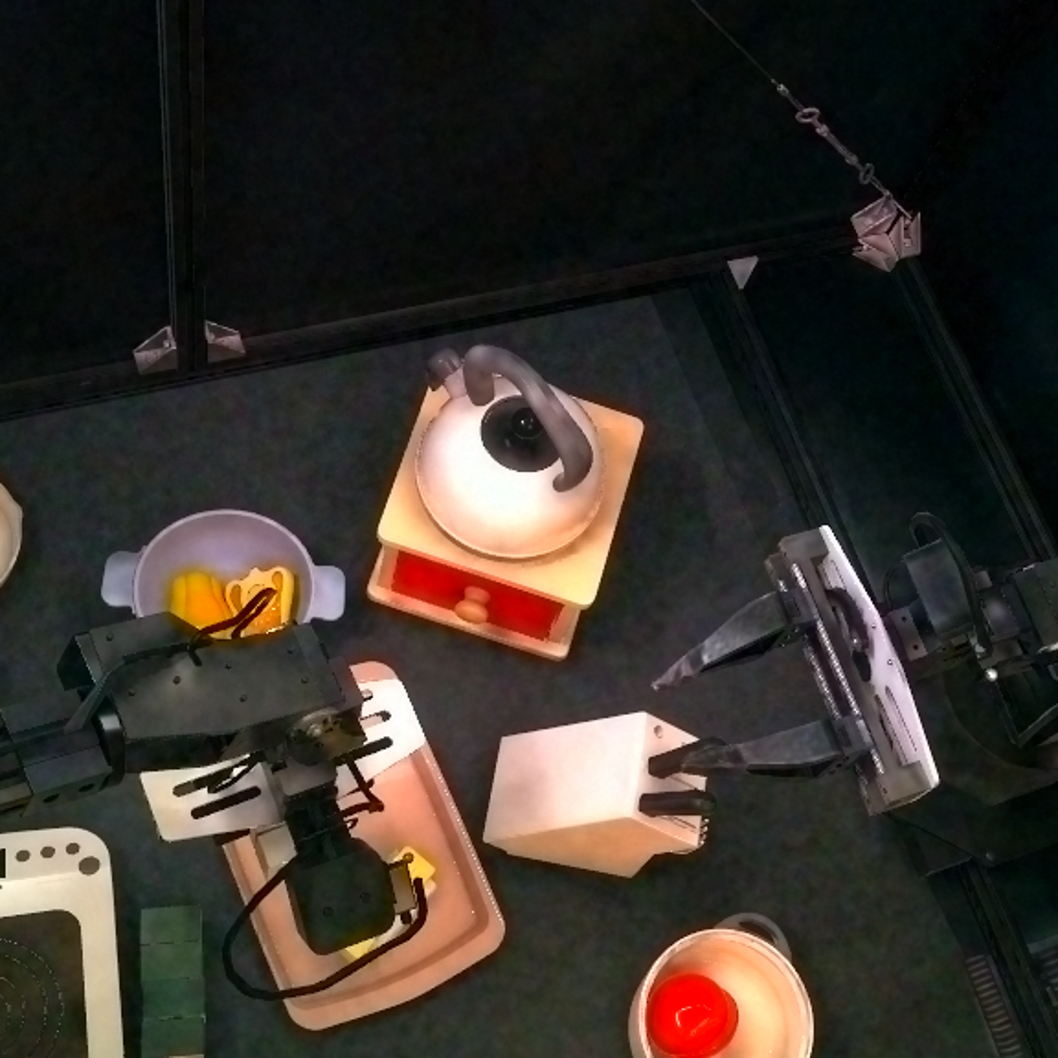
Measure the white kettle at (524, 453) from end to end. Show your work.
Actual size ~ 12.2 cm
Endpoints: (417, 453), (604, 453)
Size in the image = 604 - 417 = 187 px
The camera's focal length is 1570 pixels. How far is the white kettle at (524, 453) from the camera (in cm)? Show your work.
Distance = focal length * actual size / size in the image = 1570 * 12.2 / 187 = 102.4 cm
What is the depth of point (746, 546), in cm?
121.2
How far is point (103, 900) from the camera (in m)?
0.968
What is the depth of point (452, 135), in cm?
104.8
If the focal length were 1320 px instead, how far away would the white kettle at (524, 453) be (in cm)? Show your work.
Distance = focal length * actual size / size in the image = 1320 * 12.2 / 187 = 86.1 cm
